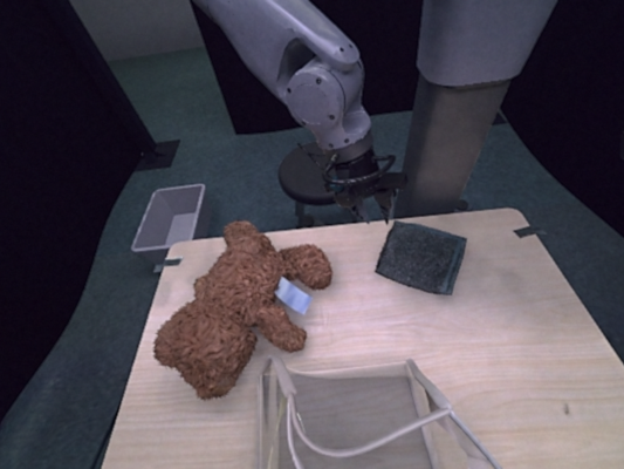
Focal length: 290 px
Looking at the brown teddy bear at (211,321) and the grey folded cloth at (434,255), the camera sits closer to the brown teddy bear.
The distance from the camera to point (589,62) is 124 centimeters.
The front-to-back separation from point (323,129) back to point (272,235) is 29 centimeters.
